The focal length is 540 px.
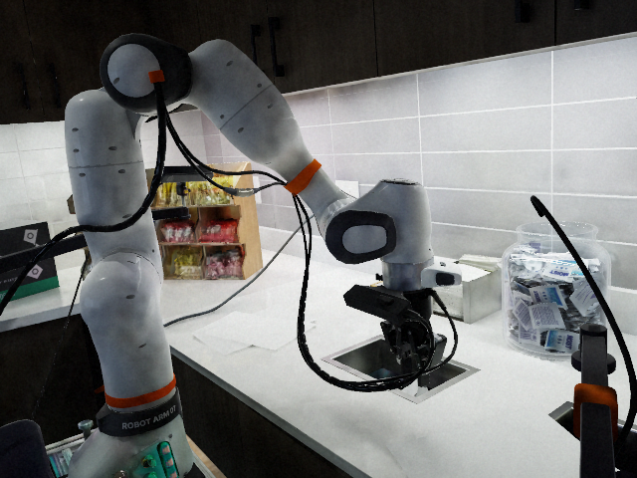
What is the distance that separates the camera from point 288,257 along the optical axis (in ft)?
7.204

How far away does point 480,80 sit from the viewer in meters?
1.386

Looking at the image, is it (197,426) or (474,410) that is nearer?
(474,410)

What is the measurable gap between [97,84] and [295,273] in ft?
3.358

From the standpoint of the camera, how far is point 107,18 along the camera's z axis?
6.628 feet

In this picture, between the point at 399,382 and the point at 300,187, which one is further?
the point at 300,187

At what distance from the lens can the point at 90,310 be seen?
750 millimetres

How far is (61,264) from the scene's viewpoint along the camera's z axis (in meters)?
2.324

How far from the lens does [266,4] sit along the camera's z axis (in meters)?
1.494

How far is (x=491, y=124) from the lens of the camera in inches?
54.61

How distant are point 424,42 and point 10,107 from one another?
1.484m

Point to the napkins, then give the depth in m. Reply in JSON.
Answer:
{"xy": [492, 266], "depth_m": 1.416}

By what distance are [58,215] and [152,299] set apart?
1.736 meters

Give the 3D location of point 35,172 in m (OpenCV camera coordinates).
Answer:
(-1.164, -0.272, 2.228)

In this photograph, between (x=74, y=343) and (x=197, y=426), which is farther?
(x=74, y=343)

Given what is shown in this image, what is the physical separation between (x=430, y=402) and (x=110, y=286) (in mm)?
594

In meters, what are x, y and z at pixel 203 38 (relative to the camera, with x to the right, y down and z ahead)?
(-0.383, -0.668, 1.806)

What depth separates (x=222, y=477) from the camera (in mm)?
992
